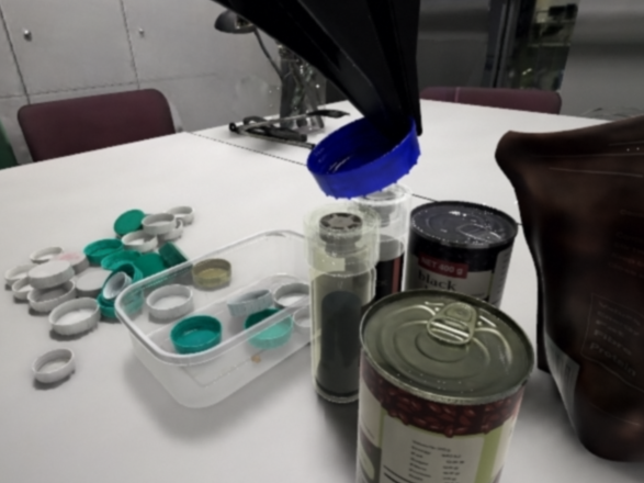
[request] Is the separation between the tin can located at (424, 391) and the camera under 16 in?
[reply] yep
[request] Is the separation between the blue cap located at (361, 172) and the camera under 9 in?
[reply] yep
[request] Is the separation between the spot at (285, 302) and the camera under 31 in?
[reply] yep
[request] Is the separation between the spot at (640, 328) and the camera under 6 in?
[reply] nope
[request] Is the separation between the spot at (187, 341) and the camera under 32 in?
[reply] yep
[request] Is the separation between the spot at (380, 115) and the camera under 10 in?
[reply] yep
